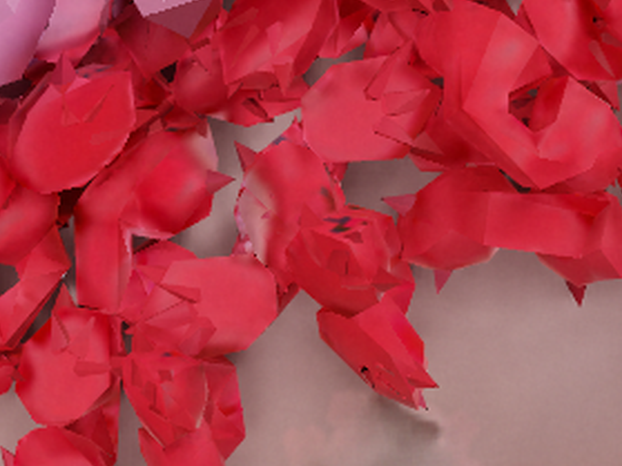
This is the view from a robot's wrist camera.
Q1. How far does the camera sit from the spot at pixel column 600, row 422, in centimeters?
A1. 17.6 cm

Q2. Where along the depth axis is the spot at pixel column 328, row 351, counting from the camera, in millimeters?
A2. 181 mm

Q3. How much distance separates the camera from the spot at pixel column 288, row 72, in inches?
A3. 6.2 in

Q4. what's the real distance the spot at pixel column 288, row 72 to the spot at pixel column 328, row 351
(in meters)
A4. 0.042 m

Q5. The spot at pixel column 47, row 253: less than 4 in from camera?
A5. no

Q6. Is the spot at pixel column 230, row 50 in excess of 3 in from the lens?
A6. yes

